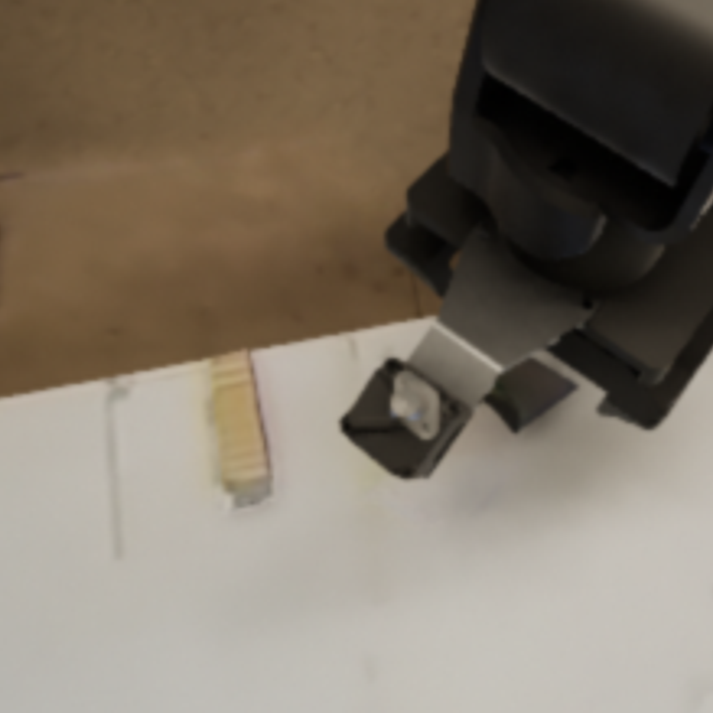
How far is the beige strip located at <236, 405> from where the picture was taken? 17.0 inches.
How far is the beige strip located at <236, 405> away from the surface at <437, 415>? 8.8 inches.
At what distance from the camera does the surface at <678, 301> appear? 9.7 inches.
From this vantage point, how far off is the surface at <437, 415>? 8.7 inches.
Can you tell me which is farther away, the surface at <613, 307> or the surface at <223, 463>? The surface at <223, 463>.
